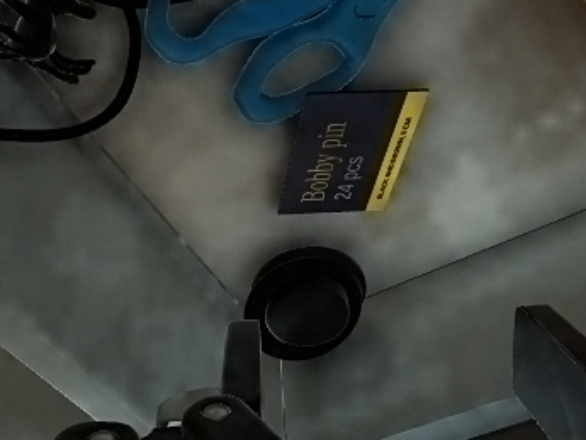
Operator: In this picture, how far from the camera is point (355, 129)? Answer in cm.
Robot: approx. 23.9 centimetres
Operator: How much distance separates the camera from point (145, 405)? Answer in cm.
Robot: approx. 23.6 centimetres
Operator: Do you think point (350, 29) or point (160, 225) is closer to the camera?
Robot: point (350, 29)
